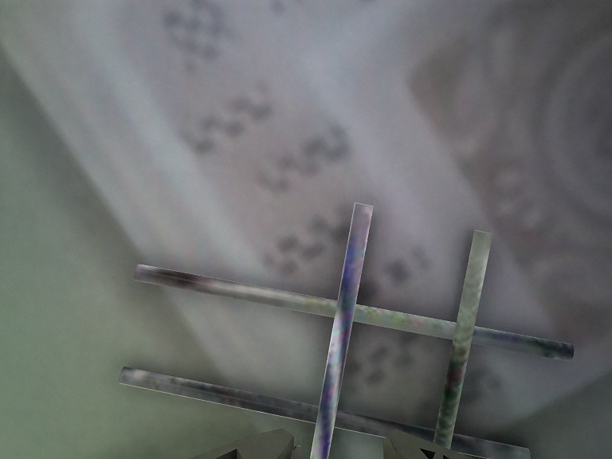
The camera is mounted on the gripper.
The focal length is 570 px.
Q1. Tell me if the tool tip is pointed at the thin rod located at column 444, row 424 with no more than 1.4 cm of miss. Yes or no?
A1. no

Q2. You're looking through the wrist camera. How would you move to aim straight at point column 512, row 336?
A2. You'd go 4.4 cm right and 1.5 cm up.

Q3. How far apart are the jaw tips and point column 460, row 308?
A3. About 4.8 cm straight-line.

Q4. Compute the distance along the gripper's forward axis from the finger tips to the thin rod located at column 444, row 424.
A4. About 2.9 cm, forward only.

Q5. Should the hand be moved left or right to match up with point column 170, row 378?
A5. Left, that's it.

Q6. If the gripper moves 8 cm in the direction it points, is it still short of point column 512, row 336, or not? Yes or no?
A6. no

